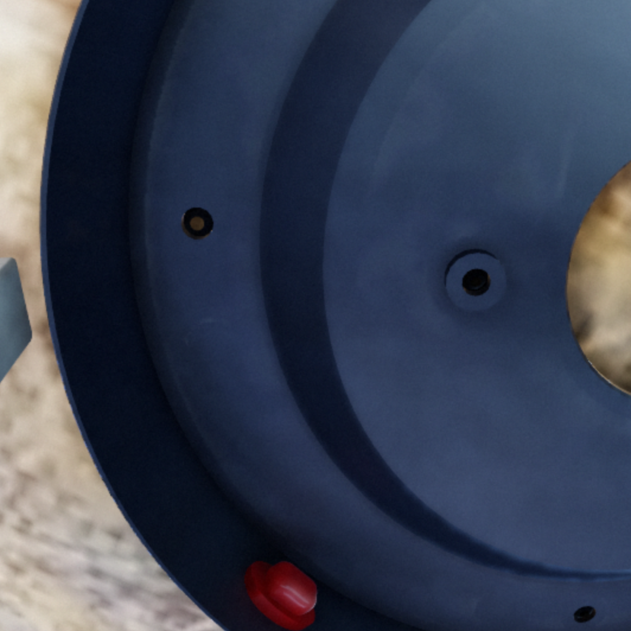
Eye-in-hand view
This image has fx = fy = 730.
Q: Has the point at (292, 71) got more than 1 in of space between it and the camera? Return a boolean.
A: true
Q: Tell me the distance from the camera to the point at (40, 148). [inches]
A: approx. 3.5 in
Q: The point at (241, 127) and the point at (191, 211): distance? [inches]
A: approx. 0.5 in
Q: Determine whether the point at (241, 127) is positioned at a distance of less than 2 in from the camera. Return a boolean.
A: false
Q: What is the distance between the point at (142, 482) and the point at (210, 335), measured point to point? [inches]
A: approx. 0.8 in
